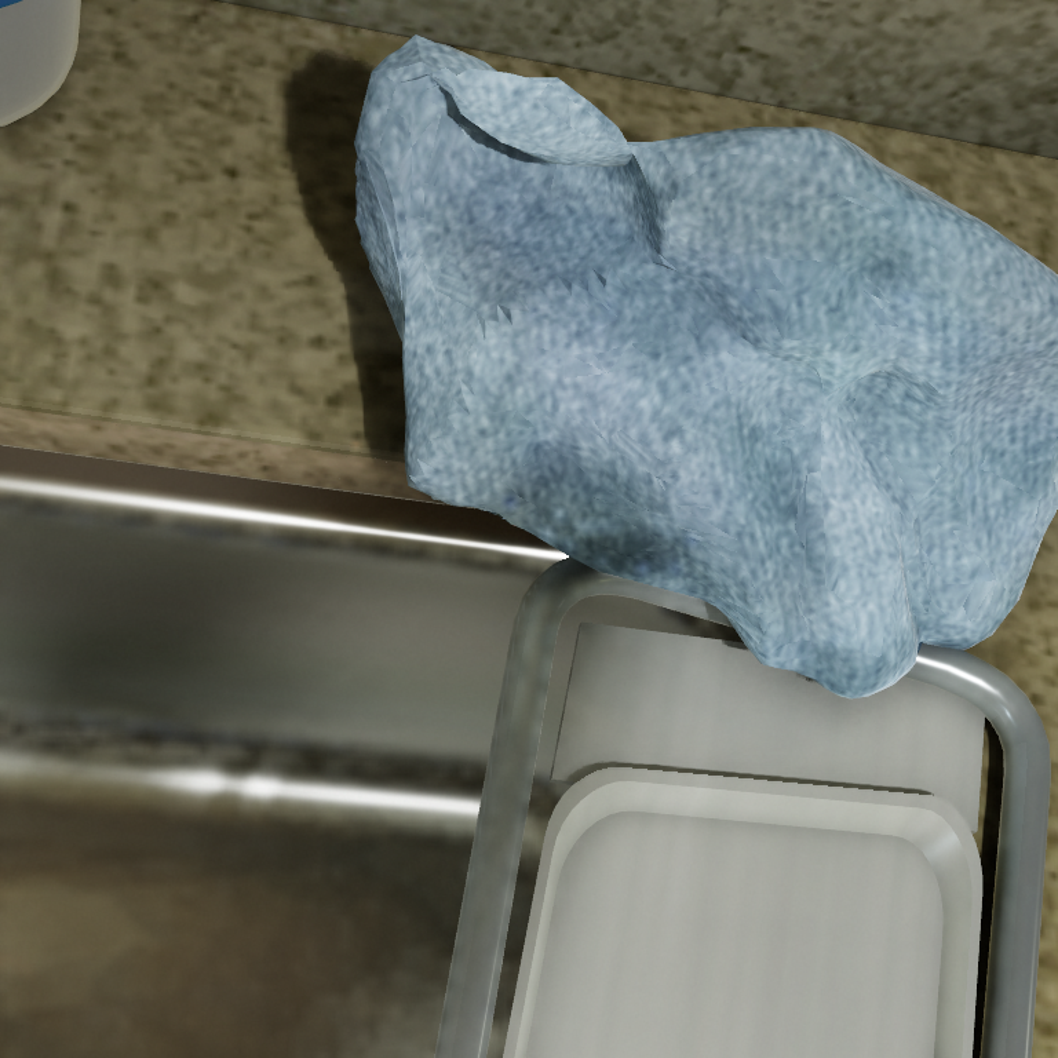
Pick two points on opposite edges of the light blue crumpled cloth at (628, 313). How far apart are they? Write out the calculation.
Physical size ≈ 15.1 cm
Edge pixels: (356, 177), (1049, 524)
Size in the image = √((1049 − 356)² + (524 − 177)²) = 775 px
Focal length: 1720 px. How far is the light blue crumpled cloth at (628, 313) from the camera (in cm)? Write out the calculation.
Distance from the camera = focal length × physical size ÷ size in the image = 1720 × 15.1 ÷ 775 = 33.5 cm
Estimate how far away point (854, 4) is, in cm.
37.9
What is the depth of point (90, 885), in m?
0.448
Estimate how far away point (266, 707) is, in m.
0.455
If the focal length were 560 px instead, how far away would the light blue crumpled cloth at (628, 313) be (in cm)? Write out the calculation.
Distance from the camera = focal length × physical size ÷ size in the image = 560 × 15.1 ÷ 775 = 10.9 cm
